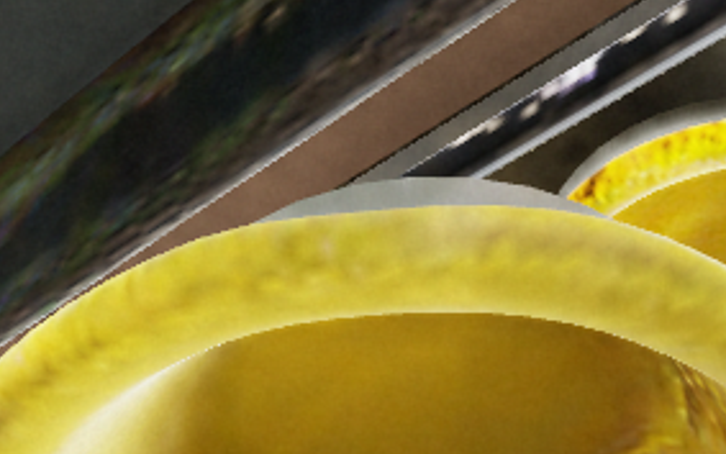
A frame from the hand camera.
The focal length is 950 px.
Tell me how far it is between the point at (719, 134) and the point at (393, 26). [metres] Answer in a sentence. A string stretched from the point at (719, 134) to the point at (393, 26) would measure 0.035 m.
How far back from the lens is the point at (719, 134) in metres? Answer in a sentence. The point at (719, 134) lies at roughly 0.095 m from the camera.
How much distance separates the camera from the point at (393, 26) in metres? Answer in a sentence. In camera coordinates, the point at (393, 26) has a depth of 0.096 m.
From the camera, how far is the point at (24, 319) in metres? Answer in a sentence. The picture puts the point at (24, 319) at a depth of 0.123 m.
